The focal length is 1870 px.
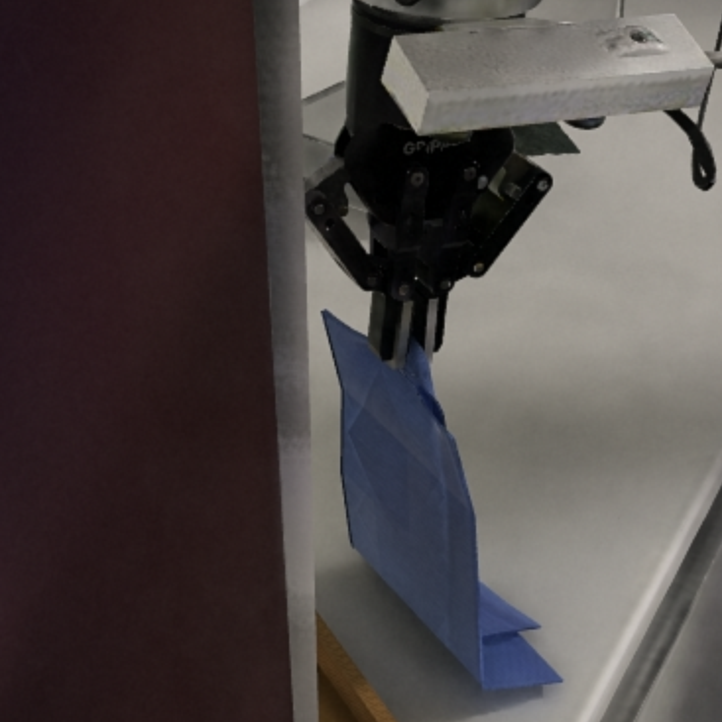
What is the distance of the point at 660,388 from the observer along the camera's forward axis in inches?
46.16

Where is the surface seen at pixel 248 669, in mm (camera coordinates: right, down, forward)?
(-29, 81, 491)

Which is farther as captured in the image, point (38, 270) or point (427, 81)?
point (427, 81)

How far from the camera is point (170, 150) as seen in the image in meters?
0.392

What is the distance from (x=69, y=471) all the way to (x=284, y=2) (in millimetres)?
125

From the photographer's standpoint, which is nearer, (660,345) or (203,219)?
(203,219)

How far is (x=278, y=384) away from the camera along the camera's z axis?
473 millimetres

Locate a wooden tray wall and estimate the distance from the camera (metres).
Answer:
(339, 673), 0.899 metres

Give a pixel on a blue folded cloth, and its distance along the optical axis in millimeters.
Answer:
(412,538), 929 millimeters

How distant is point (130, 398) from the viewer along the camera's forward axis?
39.6 centimetres

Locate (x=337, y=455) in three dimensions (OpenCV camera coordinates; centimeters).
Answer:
(-1.4, 5.6, 111.0)

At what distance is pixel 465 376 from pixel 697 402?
145 millimetres

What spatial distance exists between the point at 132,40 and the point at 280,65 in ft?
0.241

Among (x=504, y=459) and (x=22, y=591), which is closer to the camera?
(x=22, y=591)

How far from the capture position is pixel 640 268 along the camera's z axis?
1311 millimetres

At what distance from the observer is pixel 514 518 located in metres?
1.054

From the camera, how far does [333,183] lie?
2.675 feet

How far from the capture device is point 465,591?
2.914 ft

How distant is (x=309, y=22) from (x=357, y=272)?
37.41 inches
